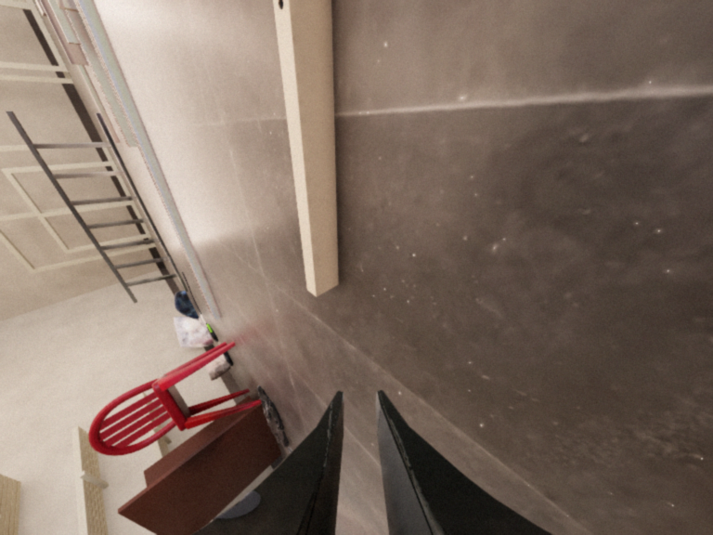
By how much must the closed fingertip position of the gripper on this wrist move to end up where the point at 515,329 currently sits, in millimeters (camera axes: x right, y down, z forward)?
(113, -13, 59)

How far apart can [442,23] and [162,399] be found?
195.1 centimetres

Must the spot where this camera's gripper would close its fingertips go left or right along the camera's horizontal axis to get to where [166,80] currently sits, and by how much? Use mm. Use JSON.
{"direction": "left", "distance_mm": 391}

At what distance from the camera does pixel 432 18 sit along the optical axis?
0.453 ft

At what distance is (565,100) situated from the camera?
4.48 inches

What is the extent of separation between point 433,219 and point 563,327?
109 millimetres

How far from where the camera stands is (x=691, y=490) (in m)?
0.137

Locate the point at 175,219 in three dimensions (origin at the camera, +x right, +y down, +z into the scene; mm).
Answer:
(-761, -200, 1014)

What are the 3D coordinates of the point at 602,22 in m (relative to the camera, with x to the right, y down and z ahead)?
(0.100, -0.099, 0.098)

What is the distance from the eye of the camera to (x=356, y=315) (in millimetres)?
321

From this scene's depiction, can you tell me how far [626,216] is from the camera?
0.375ft

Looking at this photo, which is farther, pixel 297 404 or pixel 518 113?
pixel 297 404

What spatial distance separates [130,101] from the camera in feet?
2.593

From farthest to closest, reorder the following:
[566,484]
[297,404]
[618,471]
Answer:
1. [297,404]
2. [566,484]
3. [618,471]

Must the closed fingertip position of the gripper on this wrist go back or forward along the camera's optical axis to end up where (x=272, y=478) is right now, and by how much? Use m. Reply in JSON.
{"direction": "back", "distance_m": 0.060}

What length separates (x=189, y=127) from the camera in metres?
0.507

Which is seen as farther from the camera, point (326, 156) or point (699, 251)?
point (326, 156)

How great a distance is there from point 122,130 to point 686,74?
4.964 feet

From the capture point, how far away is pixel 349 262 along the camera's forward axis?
0.287m

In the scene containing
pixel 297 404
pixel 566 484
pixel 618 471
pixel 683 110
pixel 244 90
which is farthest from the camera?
pixel 297 404

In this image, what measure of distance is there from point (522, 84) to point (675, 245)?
10.2cm

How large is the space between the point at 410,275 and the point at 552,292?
104 millimetres

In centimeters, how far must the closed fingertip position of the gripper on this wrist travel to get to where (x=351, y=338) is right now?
24.8

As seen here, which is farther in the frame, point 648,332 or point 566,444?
point 566,444

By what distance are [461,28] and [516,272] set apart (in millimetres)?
143

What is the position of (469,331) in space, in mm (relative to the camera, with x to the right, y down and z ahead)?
(95, 53, 203)

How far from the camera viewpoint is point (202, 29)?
1.047 feet
